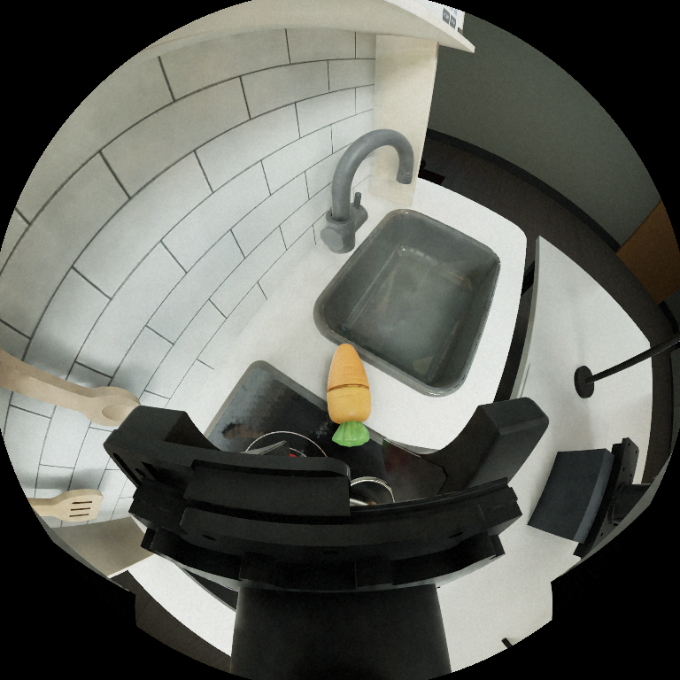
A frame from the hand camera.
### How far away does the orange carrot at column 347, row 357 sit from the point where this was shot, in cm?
20.7 cm, roughly.

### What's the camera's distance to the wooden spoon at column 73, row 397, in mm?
75 mm or so.

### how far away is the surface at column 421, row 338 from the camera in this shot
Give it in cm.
Roughly 30.6 cm from the viewpoint.

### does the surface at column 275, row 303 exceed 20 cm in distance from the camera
yep

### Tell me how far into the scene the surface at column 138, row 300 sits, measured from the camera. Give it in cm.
It's about 12.1 cm away.

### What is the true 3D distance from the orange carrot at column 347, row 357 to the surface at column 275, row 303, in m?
Roughly 0.113 m in a straight line.

